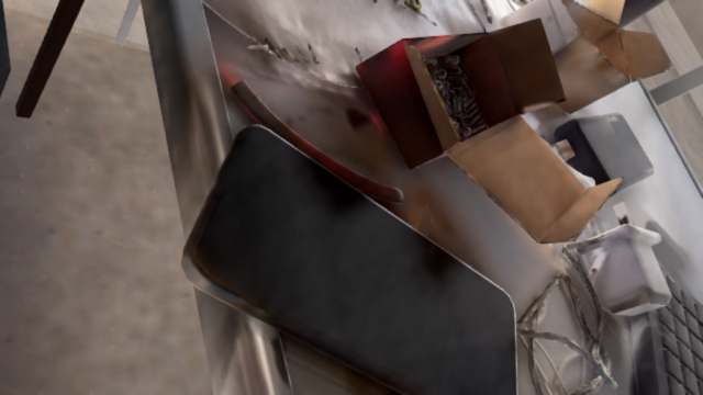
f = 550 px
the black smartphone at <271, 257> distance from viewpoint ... 19 cm
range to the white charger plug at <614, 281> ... 34 cm
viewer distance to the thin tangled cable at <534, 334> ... 27 cm
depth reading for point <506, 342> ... 26 cm
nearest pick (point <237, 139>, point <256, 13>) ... point <237, 139>
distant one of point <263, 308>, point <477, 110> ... point <477, 110>
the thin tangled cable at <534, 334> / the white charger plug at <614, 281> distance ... 11 cm
